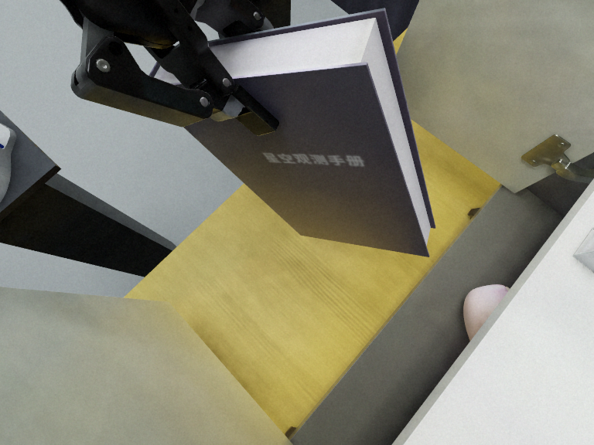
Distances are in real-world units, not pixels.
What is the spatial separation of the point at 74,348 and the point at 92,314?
56 mm

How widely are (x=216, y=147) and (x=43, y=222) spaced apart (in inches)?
18.29

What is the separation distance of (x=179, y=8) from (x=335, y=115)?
0.306 ft

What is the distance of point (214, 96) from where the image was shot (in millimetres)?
189

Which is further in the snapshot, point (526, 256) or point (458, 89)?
point (526, 256)

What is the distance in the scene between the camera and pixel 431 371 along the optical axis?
457mm

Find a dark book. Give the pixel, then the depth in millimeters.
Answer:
[379,189], 262 millimeters

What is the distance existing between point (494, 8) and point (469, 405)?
0.365 meters

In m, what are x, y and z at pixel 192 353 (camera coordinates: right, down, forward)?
(-0.115, 0.145, 0.380)

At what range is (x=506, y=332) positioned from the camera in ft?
0.914

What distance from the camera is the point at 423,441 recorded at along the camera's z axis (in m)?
0.257

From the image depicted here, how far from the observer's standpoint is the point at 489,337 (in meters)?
0.277

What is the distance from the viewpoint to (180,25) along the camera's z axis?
0.164 metres

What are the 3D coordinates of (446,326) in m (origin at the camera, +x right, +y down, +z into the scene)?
(0.205, 0.142, 0.472)

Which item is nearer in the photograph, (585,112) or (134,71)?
(134,71)

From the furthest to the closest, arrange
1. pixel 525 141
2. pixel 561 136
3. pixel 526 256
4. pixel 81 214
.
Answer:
pixel 81 214, pixel 526 256, pixel 525 141, pixel 561 136

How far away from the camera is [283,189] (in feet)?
1.060

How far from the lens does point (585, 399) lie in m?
0.268
